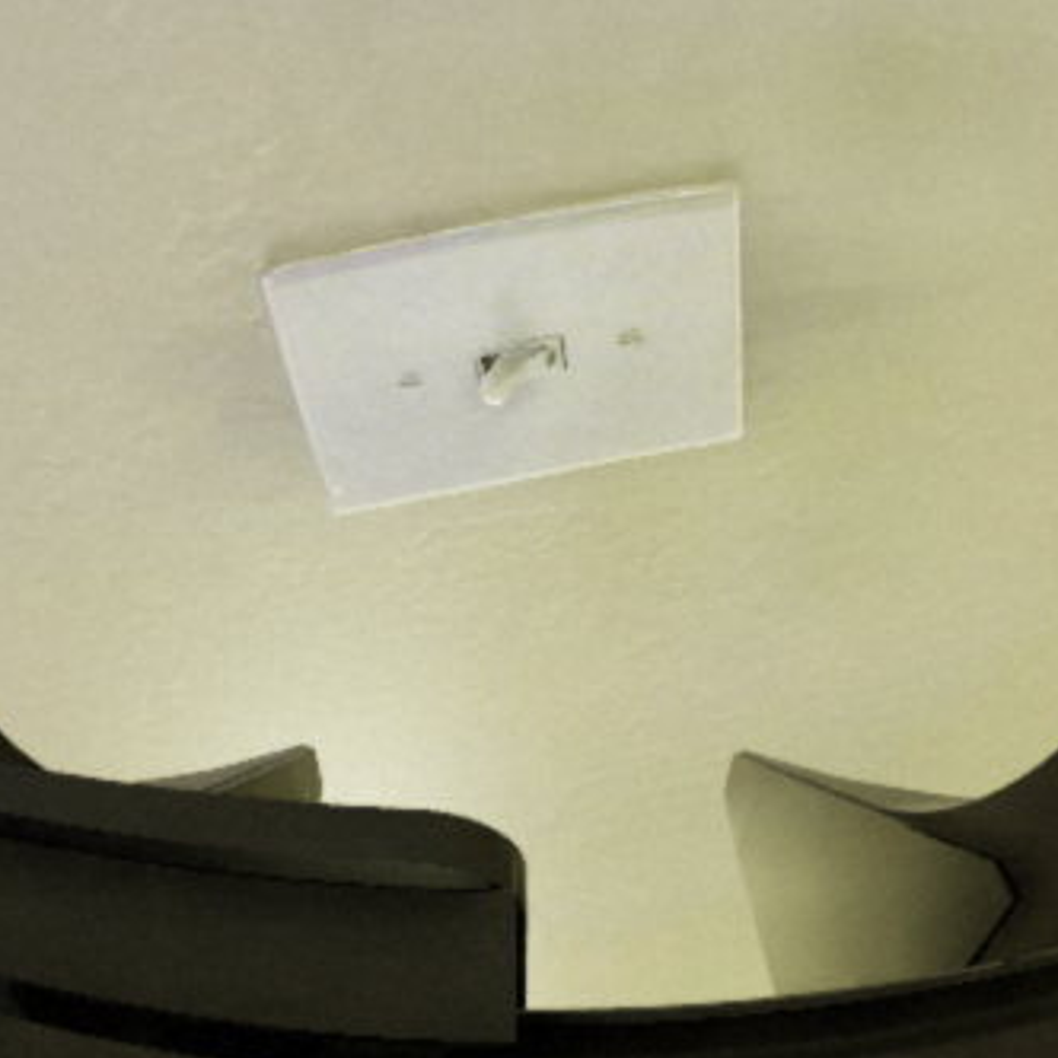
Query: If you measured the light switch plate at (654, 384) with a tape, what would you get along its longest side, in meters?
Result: 0.122 meters
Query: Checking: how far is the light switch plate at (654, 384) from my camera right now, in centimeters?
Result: 25.8 centimeters
